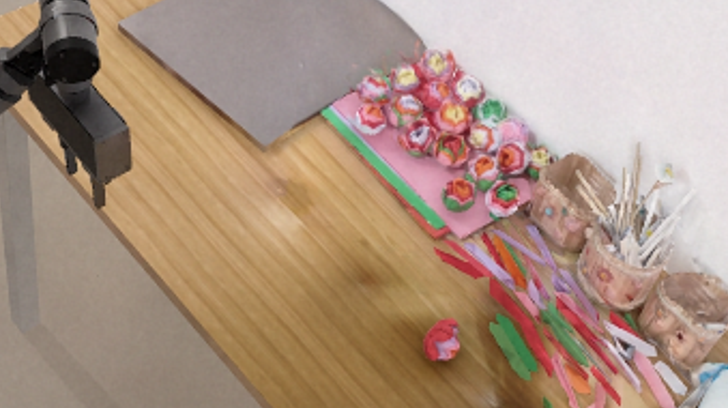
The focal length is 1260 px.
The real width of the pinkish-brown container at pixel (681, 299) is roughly 0.1m.
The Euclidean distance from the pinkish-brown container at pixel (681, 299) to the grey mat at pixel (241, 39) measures 0.8m.
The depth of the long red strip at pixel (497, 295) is 1.8m.
